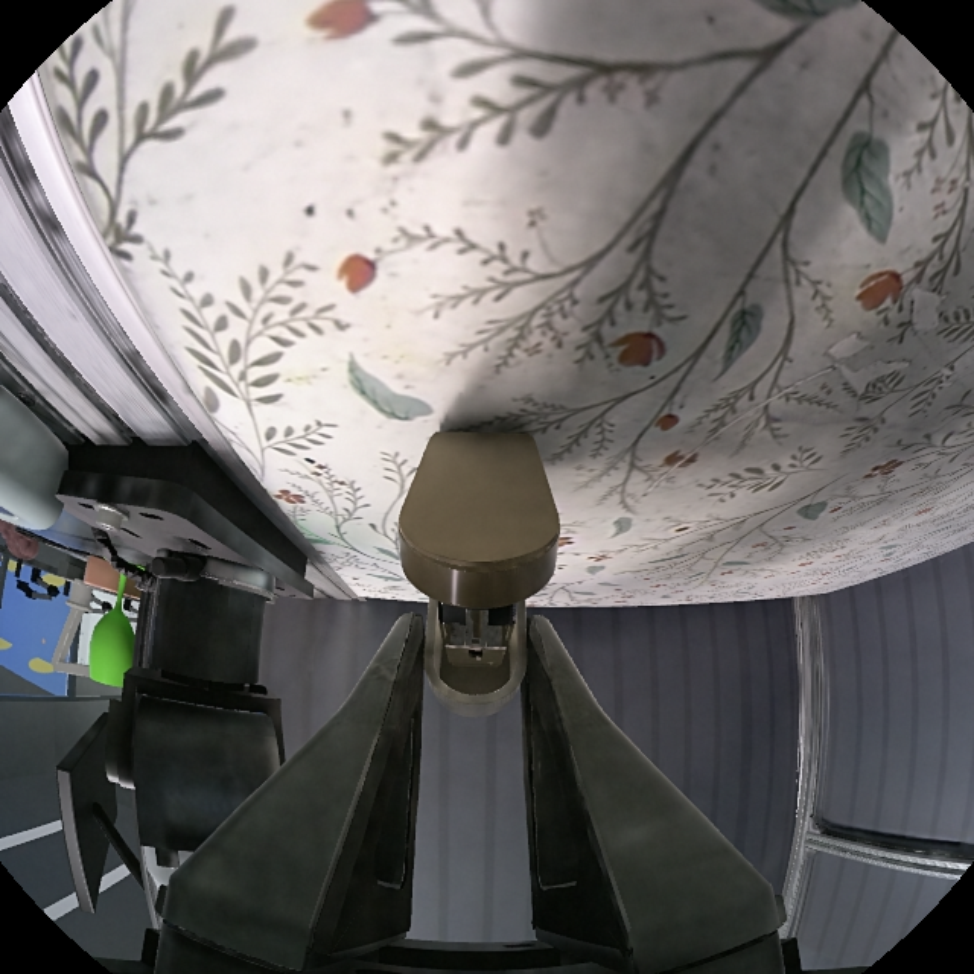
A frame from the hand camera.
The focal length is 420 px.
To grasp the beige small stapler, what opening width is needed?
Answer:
It's about 0.024 metres across.
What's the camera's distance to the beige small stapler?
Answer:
I'd estimate 0.071 metres.
